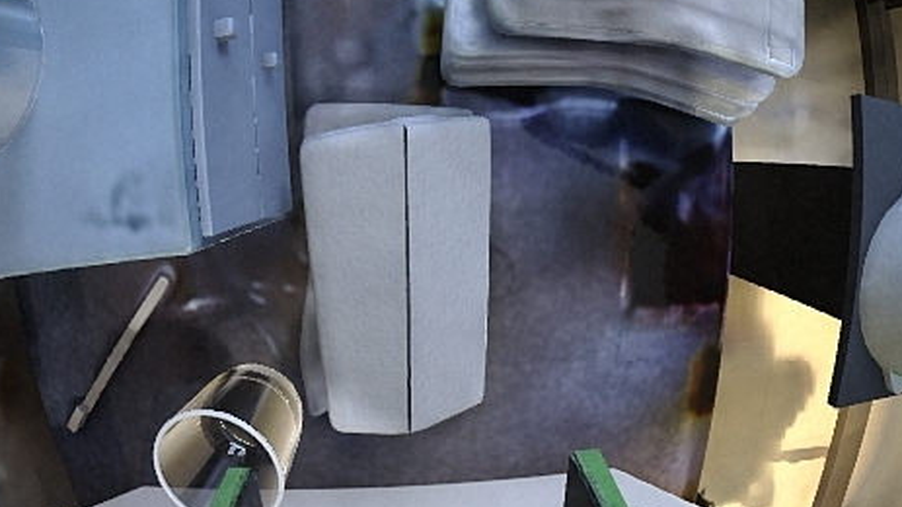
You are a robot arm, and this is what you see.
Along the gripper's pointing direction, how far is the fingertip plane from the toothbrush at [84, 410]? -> 161mm
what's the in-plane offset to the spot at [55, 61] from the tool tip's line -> Left 132mm, then up 135mm
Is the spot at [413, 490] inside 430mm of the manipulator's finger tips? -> Yep
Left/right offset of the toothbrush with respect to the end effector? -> Left 236mm
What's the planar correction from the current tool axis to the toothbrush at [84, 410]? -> Left 236mm, then down 77mm
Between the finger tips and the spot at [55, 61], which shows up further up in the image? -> The spot at [55, 61]
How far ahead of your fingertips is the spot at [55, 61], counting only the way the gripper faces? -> 43mm
